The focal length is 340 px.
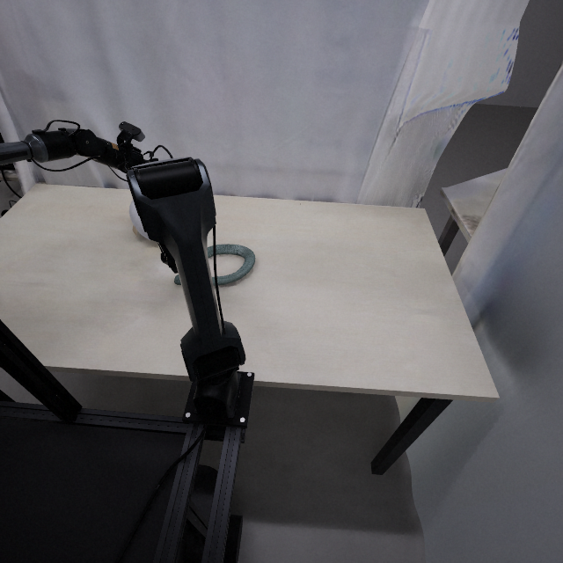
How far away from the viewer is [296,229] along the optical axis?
1.116 m

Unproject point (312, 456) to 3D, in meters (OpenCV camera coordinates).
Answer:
(0.122, 0.684, 1.334)

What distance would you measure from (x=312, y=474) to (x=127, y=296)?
0.954 meters

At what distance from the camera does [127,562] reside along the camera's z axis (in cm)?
52.7

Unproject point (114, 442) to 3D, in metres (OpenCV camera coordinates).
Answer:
(-0.315, 0.305, 0.644)

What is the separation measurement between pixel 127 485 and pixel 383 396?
1178 millimetres

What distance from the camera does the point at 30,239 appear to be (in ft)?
3.392

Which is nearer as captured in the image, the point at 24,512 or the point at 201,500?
the point at 24,512

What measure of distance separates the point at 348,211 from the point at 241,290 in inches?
20.27

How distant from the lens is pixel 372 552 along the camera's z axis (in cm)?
113.6

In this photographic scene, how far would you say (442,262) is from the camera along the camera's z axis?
103.2cm

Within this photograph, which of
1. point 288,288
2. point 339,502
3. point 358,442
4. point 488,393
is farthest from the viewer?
point 358,442

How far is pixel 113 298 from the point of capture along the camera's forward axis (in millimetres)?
890

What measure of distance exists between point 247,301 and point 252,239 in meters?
0.252

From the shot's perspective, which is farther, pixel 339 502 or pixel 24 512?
pixel 339 502

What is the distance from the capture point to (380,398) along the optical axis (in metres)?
1.507

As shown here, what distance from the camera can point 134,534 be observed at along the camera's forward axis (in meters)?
0.547

